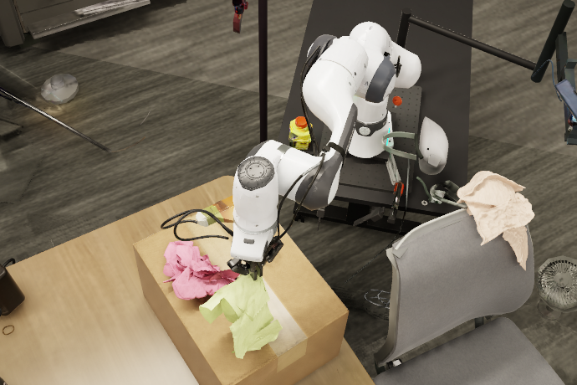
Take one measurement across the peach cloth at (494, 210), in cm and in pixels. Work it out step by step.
Actual span: about 21.5 cm
Endpoints: (458, 190), (526, 229)
Apparent span = sqrt((526 - 458)^2 + (229 - 190)^2) = 78 px
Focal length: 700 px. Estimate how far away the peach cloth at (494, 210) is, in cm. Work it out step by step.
Distance from the camera = focal length * actual span / apparent span = 700 * 21.5 / 78 = 192.9 cm
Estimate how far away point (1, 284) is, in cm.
182.6
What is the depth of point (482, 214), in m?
1.79
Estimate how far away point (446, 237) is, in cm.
181.0
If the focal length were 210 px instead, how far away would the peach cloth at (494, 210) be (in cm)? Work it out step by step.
Distance from the camera = focal length * actual span / apparent span = 210 * 21.5 / 78 = 57.9 cm
